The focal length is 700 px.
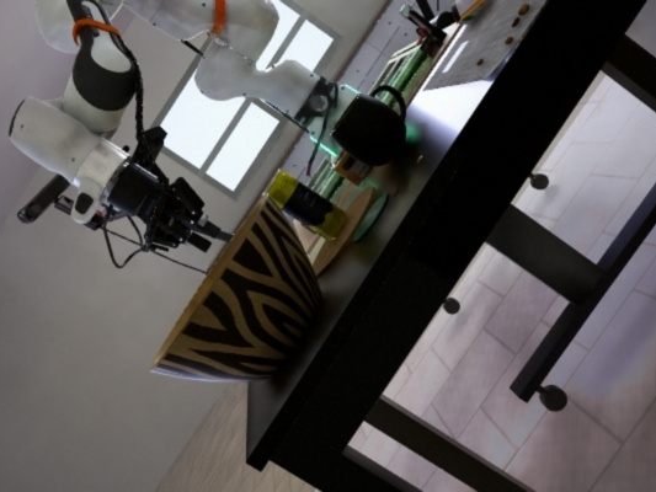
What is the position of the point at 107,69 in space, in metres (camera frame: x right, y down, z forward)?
(-0.331, -0.265, 1.038)

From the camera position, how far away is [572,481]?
4.910 feet

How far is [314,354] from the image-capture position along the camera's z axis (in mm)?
867

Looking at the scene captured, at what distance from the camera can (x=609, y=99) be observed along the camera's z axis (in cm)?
251.4

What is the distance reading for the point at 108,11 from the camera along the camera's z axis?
4.508 ft

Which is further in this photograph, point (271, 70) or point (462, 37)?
point (271, 70)

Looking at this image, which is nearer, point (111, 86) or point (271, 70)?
point (111, 86)

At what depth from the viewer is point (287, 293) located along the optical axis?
3.102 ft

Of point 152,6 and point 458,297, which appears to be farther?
point 458,297

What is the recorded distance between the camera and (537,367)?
64.96 inches

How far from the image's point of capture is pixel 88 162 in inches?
40.91

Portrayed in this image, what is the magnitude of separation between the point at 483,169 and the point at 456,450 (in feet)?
2.346

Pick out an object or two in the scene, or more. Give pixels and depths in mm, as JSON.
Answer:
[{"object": "green disc", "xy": [379, 207], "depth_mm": 1020}, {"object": "black mug", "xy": [360, 127], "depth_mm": 1134}, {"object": "wooden bowl", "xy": [266, 279], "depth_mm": 919}, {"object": "round wooden board", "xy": [319, 263], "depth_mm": 1166}, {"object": "drink can", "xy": [318, 220], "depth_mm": 1154}]

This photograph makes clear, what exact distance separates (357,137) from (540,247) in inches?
26.21

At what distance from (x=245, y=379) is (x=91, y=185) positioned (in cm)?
37.4

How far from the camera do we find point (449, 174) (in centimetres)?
87.8

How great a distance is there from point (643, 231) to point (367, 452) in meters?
1.368

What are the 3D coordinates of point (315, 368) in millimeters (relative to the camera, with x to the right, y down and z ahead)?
(-15, 151, 859)
